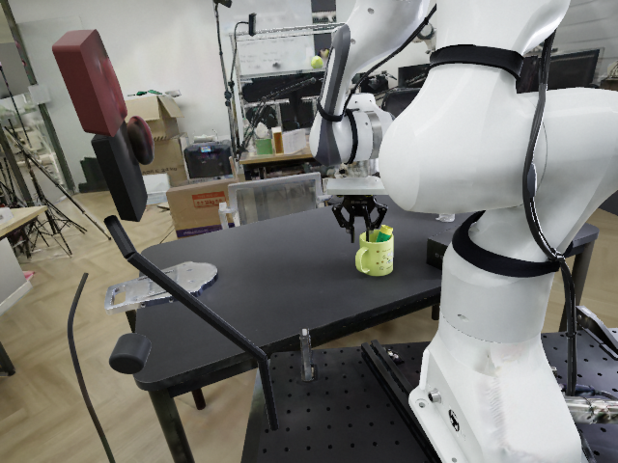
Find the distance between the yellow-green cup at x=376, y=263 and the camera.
916 millimeters

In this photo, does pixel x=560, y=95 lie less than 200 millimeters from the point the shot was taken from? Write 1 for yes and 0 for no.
0

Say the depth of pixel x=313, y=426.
519 millimeters

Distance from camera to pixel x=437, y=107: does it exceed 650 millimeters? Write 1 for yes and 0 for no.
0

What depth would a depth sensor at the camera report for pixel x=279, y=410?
550 millimeters

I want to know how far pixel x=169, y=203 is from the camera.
2278 millimeters

